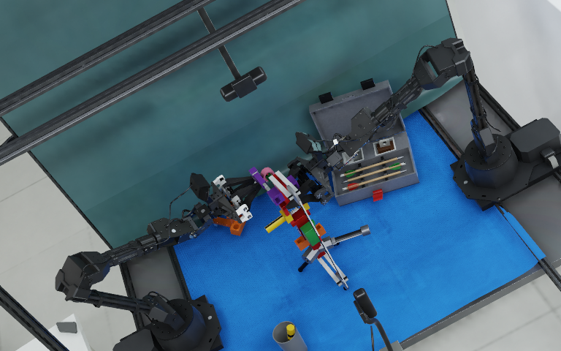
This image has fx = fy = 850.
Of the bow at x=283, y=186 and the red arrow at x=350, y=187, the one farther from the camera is the red arrow.
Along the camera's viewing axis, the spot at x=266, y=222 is 2.48 m out.
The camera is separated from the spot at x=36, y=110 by 2.17 m.
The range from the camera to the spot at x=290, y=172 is 2.10 m.
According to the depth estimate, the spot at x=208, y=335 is 2.24 m from the camera.
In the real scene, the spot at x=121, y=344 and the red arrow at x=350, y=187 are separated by 0.76 m, point to point.
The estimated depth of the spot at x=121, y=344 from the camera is 2.27 m.
